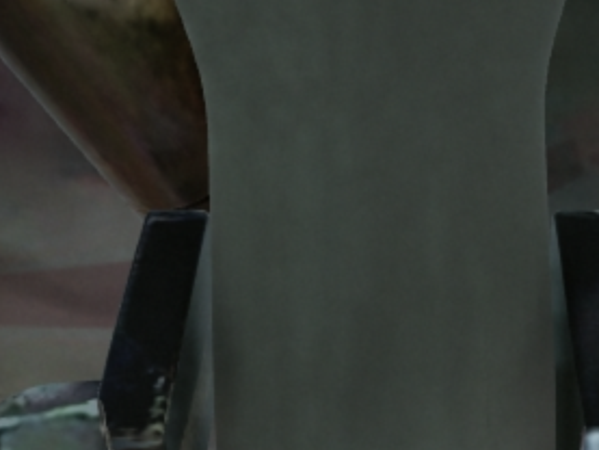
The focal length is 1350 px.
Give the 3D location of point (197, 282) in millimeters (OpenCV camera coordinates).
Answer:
(-11, 6, 149)

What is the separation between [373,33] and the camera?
0.12 m

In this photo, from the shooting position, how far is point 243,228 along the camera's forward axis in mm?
137

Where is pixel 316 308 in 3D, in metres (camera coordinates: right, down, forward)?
(0.002, 0.008, 0.133)

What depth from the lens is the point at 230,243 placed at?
0.458 ft

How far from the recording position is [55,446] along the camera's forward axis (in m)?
0.11

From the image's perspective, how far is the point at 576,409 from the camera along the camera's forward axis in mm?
133

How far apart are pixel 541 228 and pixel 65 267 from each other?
0.380 ft

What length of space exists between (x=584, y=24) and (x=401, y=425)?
79 mm

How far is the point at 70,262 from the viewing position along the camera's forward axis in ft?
0.77

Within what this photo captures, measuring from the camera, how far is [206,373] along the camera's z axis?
154 mm

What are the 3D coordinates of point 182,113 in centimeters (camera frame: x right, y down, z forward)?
(-1.5, -1.4, 17.5)

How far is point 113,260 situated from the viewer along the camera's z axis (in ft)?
0.77

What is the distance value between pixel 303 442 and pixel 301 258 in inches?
0.74

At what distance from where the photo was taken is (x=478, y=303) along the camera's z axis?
133mm
